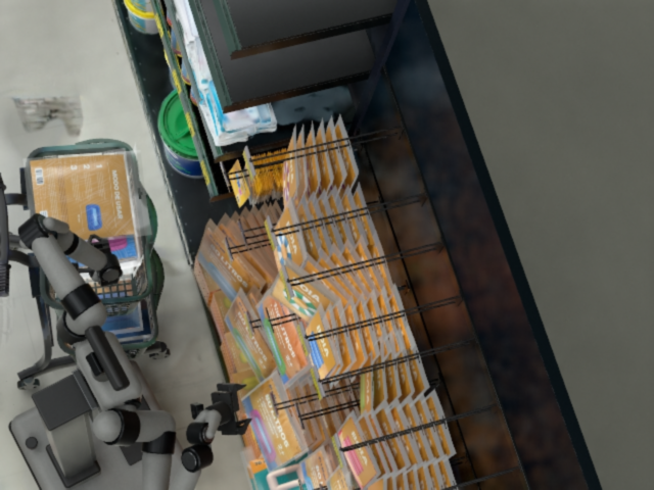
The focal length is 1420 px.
which one closer to camera, the point at 341,135 or the point at 7,324?

the point at 341,135

Which of these two is further from the camera: the point at 300,148, the point at 158,387?

the point at 158,387

The point at 384,1 and the point at 336,389: how much farther off is the second one, in metres?

roughly 0.85m

